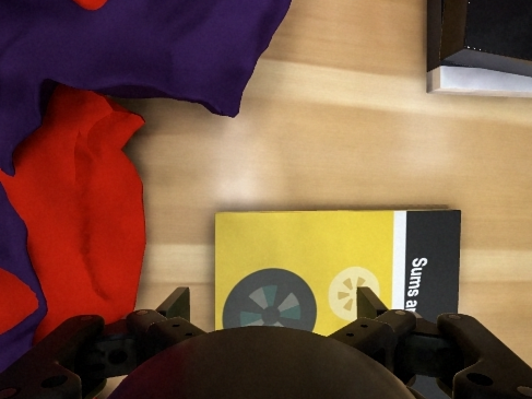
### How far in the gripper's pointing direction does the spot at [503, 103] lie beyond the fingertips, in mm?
Still 104 millimeters.

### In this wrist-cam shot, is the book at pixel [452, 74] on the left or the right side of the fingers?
Right, that's it.

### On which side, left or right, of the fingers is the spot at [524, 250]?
Right, that's it.

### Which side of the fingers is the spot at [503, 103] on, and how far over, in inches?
7.3 inches to the right or so.

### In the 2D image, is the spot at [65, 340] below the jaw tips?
Yes.

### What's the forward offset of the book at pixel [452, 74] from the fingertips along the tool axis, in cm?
Approx. 7.4 centimeters.

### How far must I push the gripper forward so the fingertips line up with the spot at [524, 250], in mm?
Looks like 109 millimeters.

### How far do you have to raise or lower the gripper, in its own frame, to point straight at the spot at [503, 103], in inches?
It's 5.1 inches up in the gripper's frame.

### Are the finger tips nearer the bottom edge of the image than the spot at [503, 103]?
Yes.

